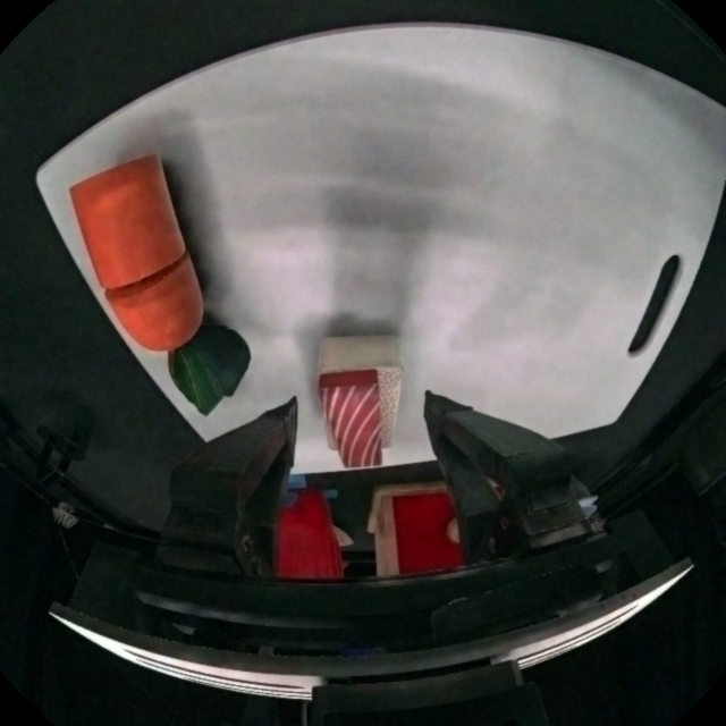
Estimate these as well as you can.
the hollow cylinder at (70, 429) depth (from camera) (millimetres) ... 190
the orange toy carrot at (167, 293)/the striped toy block at (374, 348) farther from lens ... striped toy block
less depth (the surface at (450, 477) vs the toy salmon slice at (338, 399)) ... surface at (450, 477)
